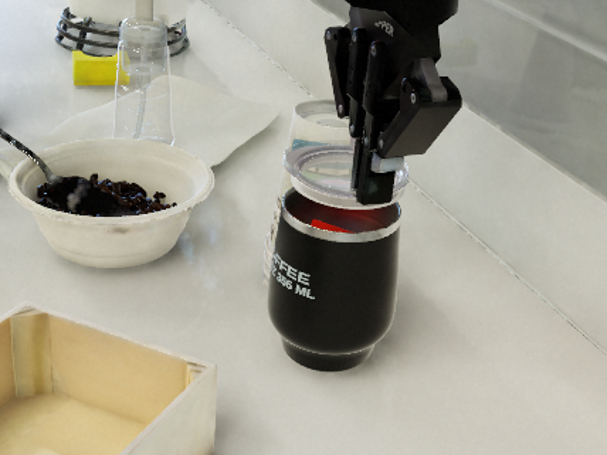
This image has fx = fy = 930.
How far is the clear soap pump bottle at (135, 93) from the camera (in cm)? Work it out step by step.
Real span ~ 5.3 cm
Edge pixels: (114, 92), (171, 95)
Apparent span = sqrt((171 - 114)**2 + (95 - 92)**2) = 57 px
Depth = focal length * real span / apparent span = 930 * 5.3 / 57 = 86.5 cm
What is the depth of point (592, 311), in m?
0.727
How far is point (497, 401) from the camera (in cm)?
63.8
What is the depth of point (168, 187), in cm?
80.3
